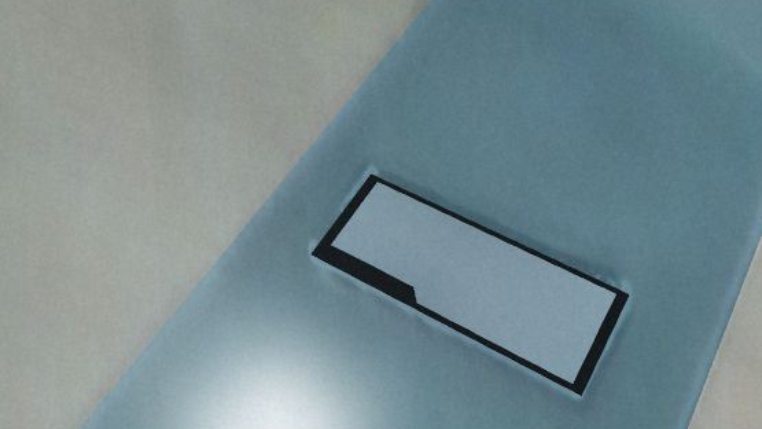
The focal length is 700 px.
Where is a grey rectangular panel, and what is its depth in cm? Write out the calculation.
Position in the image: (529, 294)
Endpoints: (341, 213), (605, 345)
Size in the image = sqrt((605 - 341)^2 + (345 - 213)^2) = 295 px
Physical size: about 25.8 cm
Depth = focal length * physical size / size in the image = 700 * 25.8 / 295 = 61.2 cm
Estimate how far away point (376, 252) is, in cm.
61.7
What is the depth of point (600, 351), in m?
0.562
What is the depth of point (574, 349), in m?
0.563
